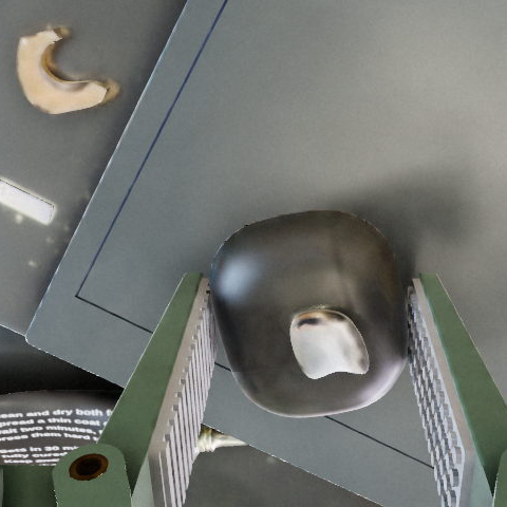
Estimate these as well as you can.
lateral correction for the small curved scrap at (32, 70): left
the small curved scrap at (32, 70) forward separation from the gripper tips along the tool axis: 1.5 inches
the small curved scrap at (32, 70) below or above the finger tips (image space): above
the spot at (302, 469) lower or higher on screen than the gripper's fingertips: lower
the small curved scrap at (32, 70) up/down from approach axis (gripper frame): up 2.3 inches
